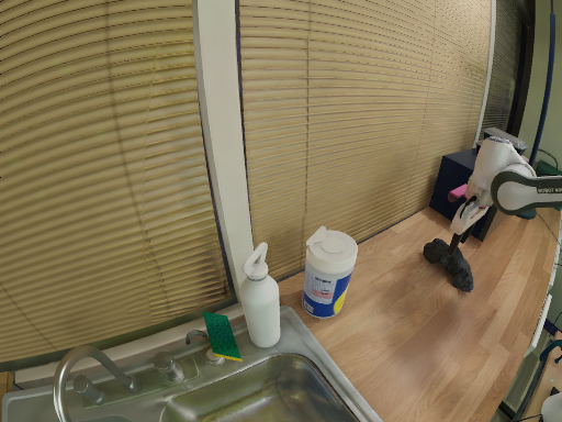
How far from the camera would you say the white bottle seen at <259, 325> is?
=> 47.0 centimetres
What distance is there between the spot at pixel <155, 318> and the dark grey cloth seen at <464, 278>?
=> 86.0 centimetres
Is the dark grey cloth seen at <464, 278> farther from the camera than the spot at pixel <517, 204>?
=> Yes
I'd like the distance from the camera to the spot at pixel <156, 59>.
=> 32.2 centimetres
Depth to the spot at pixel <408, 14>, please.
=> 50.7 centimetres
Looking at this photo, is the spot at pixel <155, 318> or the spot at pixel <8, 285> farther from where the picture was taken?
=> The spot at pixel <155, 318>
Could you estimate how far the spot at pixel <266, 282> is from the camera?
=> 43.4 centimetres
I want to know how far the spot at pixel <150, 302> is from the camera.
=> 53.5 centimetres
